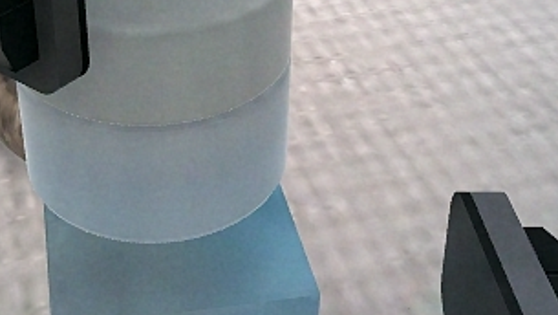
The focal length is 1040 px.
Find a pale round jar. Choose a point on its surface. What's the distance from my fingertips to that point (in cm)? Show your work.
Where the fingertips would meet: at (163, 220), depth ≈ 16.1 cm
Pale round jar: at (194, 200), depth ≈ 17.8 cm
Ahead = object depth − fingertip depth = 17.8 − 16.1 = 1.7 cm
Right of the fingertips ≈ 0.5 cm
Down from the fingertips ≈ -0.1 cm
Straight-line distance = √(ahead² + right² + down²) = √(1.7² + 0.5² + (-0.1)²) = 1.8 cm
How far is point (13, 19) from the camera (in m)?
0.15
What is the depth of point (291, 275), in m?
0.20
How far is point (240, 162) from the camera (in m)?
0.18
